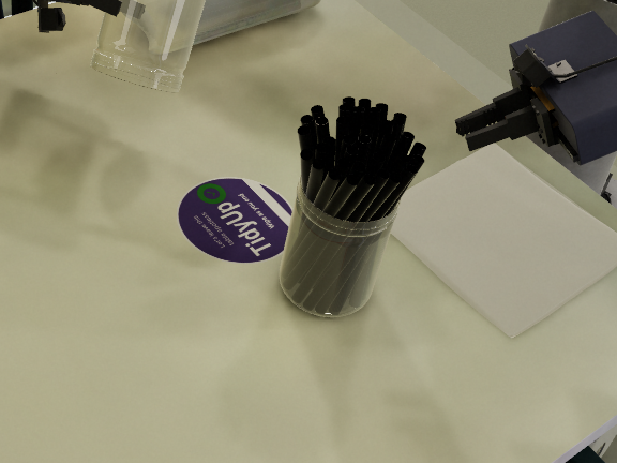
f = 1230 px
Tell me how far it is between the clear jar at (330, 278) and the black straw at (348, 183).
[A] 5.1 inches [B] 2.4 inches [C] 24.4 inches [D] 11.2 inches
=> A
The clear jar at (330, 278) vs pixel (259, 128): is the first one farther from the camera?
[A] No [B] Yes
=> A
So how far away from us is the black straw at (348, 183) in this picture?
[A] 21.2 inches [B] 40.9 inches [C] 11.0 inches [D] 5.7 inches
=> B
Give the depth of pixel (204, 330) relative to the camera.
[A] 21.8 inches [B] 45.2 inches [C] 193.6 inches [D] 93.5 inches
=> B
